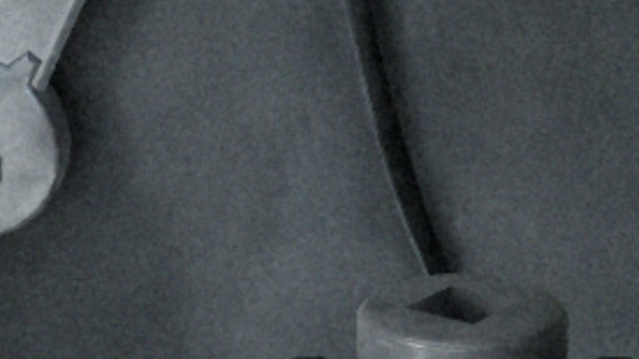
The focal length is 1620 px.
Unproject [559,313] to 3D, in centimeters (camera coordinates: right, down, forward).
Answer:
(2.1, 1.2, 14.1)

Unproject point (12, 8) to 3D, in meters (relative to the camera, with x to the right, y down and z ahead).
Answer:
(-0.040, -0.022, 0.217)

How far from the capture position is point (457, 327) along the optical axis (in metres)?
0.138

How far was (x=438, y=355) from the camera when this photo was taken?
0.445 feet

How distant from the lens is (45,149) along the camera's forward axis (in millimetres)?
223

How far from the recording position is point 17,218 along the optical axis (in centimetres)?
22.8

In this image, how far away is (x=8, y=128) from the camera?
8.76 inches

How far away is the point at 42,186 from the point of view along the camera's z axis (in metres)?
0.226

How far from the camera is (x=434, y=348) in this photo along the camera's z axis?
136mm

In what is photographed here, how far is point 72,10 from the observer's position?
0.710 ft

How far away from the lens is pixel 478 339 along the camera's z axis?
0.445ft
